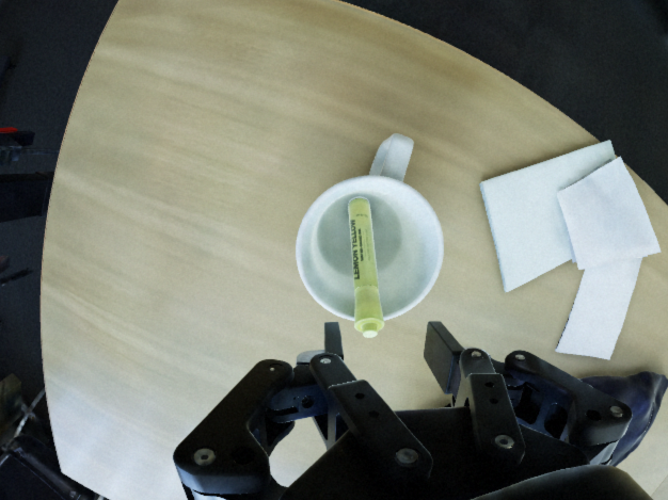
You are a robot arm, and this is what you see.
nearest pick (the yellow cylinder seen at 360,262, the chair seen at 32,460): yellow cylinder
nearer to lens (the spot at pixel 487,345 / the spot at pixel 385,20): spot at pixel 385,20
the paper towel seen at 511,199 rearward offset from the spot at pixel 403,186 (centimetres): 8.5
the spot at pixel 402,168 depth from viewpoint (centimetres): 20.8
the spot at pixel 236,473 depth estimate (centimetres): 6.2
